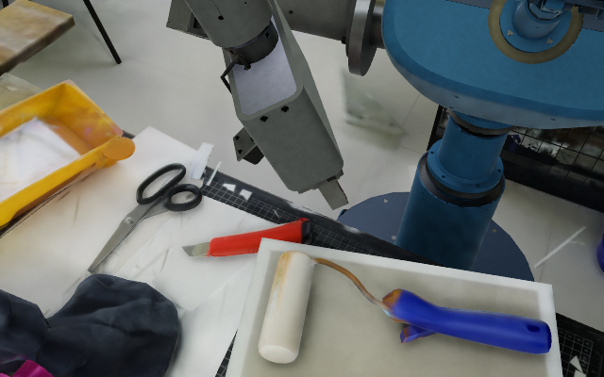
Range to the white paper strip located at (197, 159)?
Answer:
85.5 cm
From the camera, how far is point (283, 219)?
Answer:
79.0 cm
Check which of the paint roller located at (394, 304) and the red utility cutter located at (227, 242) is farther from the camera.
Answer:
the red utility cutter
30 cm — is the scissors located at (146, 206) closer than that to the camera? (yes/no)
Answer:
no
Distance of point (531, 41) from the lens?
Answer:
59.5 cm
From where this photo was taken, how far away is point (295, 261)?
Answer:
57.3 cm
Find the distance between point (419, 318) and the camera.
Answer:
54.6 cm
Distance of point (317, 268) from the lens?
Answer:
61.3 cm
